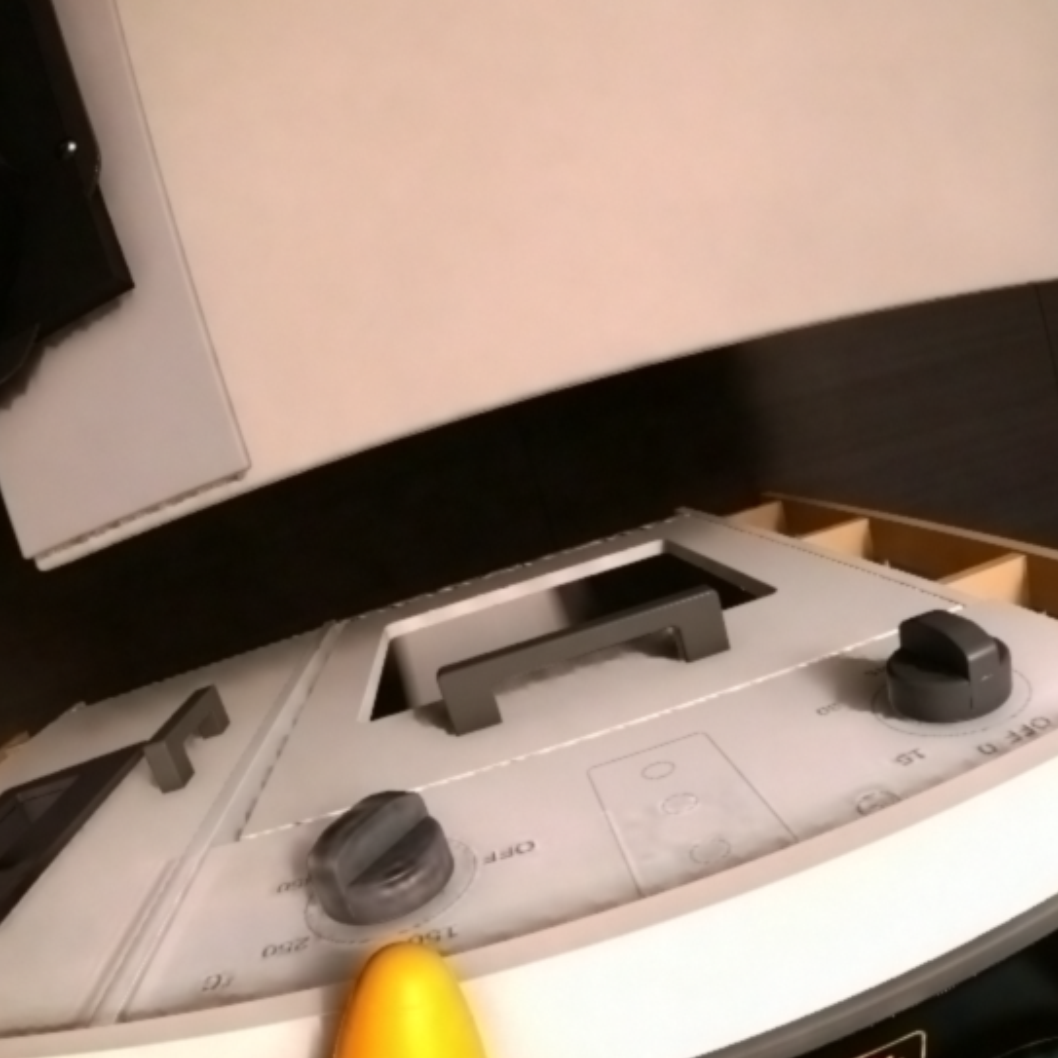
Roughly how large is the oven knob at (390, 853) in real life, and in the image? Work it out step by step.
Actual size ≈ 3.9 cm
Endpoints: (313, 892), (442, 828)
Apparent size = √((442 - 313)² + (892 - 828)²) = 144 px
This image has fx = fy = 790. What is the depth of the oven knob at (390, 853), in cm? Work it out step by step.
Distance from the camera = focal length × actual size / apparent size = 790 × 3.9 / 144 = 21.4 cm
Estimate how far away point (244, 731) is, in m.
0.417
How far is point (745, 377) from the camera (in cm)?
65.2
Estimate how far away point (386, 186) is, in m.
0.223
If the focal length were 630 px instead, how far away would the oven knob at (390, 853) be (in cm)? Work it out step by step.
Distance from the camera = focal length × actual size / apparent size = 630 × 3.9 / 144 = 17.1 cm
